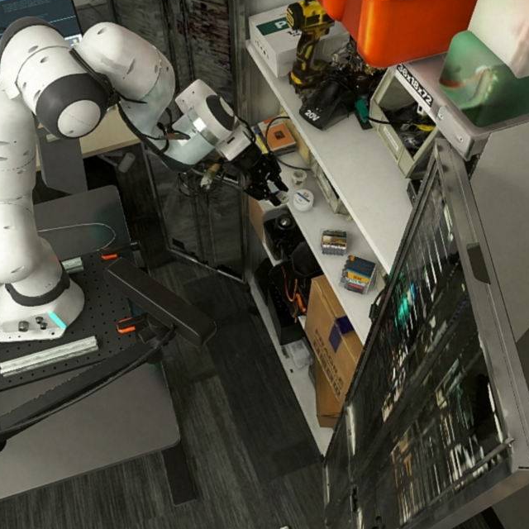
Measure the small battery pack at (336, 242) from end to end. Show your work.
Physical size ~ 7.8 cm
Opposite edges: (319, 241), (349, 243)
Size in pixels = sqrt((349 - 319)**2 + (243 - 241)**2) = 30 px
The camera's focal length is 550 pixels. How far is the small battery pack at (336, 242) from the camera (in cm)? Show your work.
Depth = focal length * physical size / size in pixels = 550 * 7.8 / 30 = 143.0 cm
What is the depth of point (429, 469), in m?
0.753
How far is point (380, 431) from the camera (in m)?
1.015
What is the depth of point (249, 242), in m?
2.232
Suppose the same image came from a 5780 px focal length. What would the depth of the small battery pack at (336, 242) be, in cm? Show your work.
Depth = focal length * physical size / size in pixels = 5780 * 7.8 / 30 = 1502.8 cm
